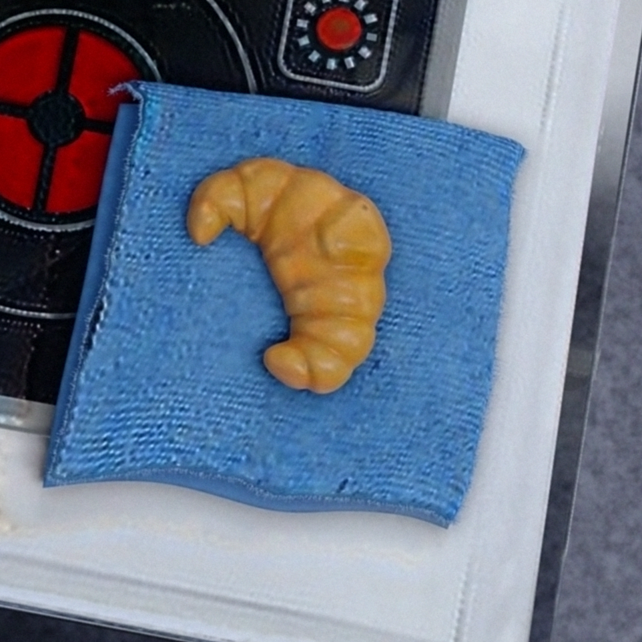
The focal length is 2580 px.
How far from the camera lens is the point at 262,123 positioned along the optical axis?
2.244ft

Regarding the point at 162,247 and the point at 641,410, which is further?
the point at 641,410

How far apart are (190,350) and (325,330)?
0.120ft

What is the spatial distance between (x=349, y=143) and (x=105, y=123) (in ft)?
0.22

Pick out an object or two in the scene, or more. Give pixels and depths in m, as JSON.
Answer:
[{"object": "blue towel", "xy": [395, 441], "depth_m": 0.682}, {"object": "croissant", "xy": [319, 257], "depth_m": 0.668}]

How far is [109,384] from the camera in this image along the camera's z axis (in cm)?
67.4

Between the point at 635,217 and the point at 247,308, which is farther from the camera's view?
the point at 635,217

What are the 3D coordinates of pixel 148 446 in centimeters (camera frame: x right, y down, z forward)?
(-4.5, 3.3, 67.5)

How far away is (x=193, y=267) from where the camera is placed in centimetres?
67.8

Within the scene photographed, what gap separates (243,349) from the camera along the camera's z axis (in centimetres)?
67.9

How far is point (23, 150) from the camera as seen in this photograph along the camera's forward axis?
693mm

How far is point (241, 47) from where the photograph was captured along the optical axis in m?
0.70

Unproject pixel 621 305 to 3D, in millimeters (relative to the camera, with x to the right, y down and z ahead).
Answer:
(159, -8, 1363)

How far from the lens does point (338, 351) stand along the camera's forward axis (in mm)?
671

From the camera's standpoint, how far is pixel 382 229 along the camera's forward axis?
2.213 feet

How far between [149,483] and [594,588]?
2.249 feet

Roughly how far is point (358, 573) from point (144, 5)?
16.5 cm
